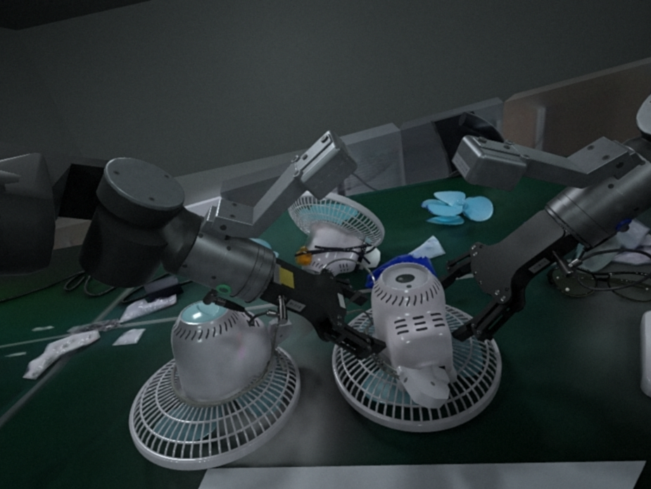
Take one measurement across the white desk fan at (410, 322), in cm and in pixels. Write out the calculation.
Actual span ≈ 18.7 cm
Edges: (402, 262), (426, 431)
Span in the image = √((426 - 402)² + (431 - 262)²) = 171 px
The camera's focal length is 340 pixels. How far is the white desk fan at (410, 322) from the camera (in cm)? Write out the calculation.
Depth = focal length · actual span / span in the image = 340 · 18.7 / 171 = 37.2 cm
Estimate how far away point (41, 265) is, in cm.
22.1
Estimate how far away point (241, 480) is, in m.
0.361
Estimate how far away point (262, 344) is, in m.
0.439
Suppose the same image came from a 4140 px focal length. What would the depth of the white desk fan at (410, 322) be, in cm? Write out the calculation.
Depth = focal length · actual span / span in the image = 4140 · 18.7 / 171 = 452.7 cm
